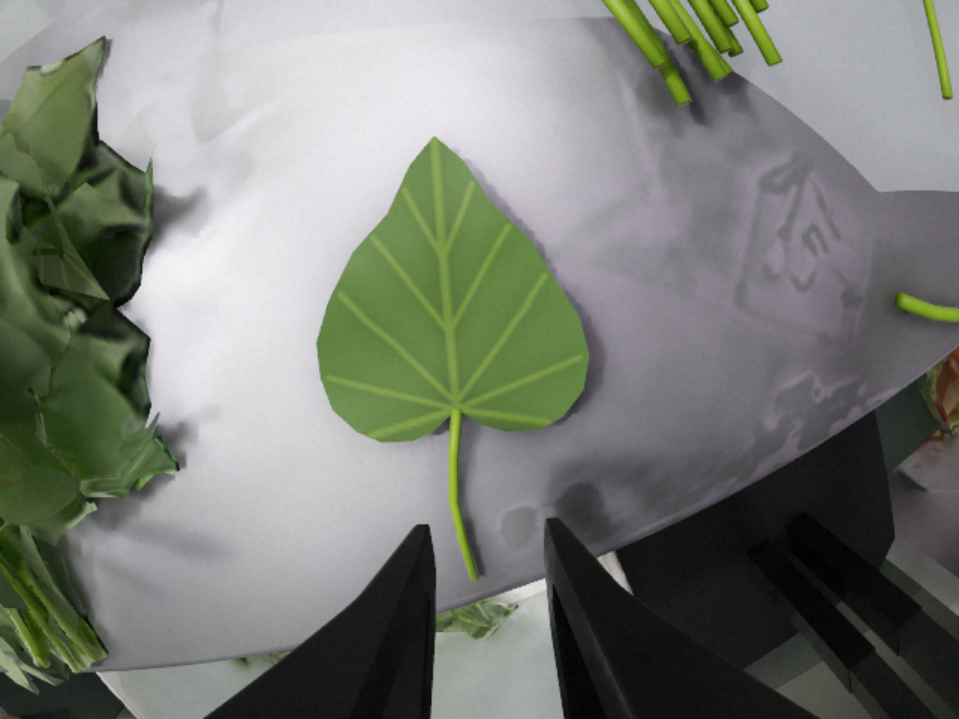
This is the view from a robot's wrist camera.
Q1. Check the distance from my fingertips to the green leaf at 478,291.
a: 0.063 meters b: 0.246 meters c: 0.125 meters
A1. a: 0.063 meters

Q2. Does reaching the surface at 71,587 mean moving the hand left or right?
a: left b: right
A2. a: left

Q3. by how far is the surface at 271,295 above or below the gripper axis in the wrist cam image
a: down 0.042 meters b: up 0.042 meters
A3. b: up 0.042 meters

